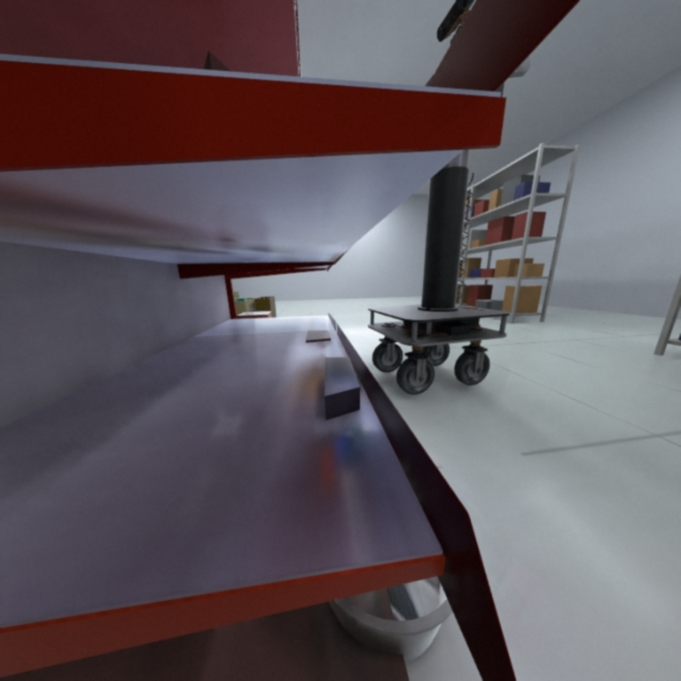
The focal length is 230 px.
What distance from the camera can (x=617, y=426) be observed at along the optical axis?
32.95 inches

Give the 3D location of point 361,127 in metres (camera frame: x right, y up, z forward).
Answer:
(0.010, 0.102, 0.110)

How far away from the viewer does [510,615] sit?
1.238 ft

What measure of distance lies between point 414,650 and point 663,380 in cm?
180.5

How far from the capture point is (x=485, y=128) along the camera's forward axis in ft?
0.382

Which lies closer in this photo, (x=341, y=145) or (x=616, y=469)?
(x=341, y=145)

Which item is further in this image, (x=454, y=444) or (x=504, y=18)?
(x=454, y=444)

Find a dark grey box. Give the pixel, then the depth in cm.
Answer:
(340, 377), 44.0 cm

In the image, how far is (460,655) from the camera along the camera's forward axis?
1.111 ft

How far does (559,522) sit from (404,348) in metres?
1.356

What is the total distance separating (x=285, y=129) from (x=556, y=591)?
73.9 cm

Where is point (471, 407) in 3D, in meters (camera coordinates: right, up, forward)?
(0.561, -0.287, 0.984)

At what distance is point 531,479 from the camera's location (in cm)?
63.0

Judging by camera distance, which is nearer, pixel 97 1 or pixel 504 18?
pixel 504 18

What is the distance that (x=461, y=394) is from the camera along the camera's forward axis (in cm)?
109.9

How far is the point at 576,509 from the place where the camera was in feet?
1.791

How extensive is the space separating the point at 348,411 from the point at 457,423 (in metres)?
0.675

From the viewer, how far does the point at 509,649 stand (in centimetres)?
34.3
